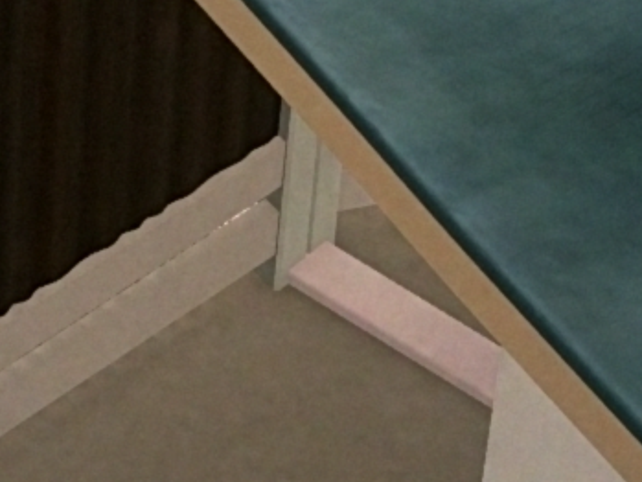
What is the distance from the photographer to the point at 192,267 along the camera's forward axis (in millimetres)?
2726

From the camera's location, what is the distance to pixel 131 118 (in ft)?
8.652

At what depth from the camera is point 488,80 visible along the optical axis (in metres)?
1.798

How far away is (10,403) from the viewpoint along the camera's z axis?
8.762 feet

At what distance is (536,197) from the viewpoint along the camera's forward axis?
1764 millimetres

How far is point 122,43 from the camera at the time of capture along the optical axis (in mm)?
2599

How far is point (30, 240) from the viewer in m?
2.623

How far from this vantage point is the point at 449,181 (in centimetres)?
176.6
